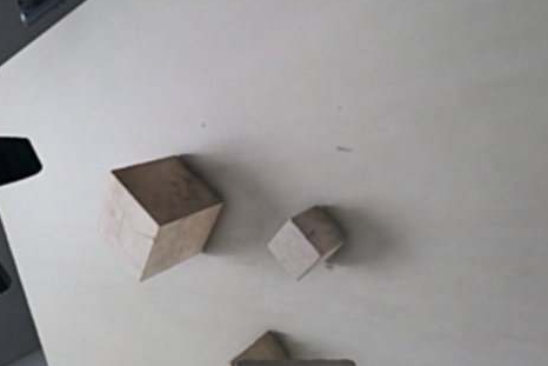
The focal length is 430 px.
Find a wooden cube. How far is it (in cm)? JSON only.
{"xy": [142, 220], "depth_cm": 38.1}
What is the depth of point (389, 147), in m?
0.31
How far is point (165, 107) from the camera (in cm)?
45.0
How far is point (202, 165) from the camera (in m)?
0.44
